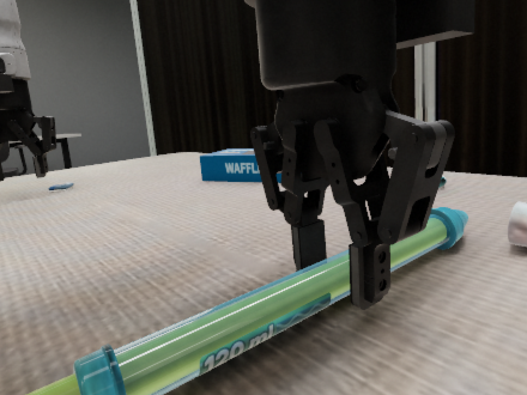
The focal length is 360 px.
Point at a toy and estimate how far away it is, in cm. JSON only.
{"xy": [279, 299], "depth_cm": 18.4}
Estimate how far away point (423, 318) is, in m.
0.199
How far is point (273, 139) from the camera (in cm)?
24.6
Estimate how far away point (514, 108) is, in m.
0.927
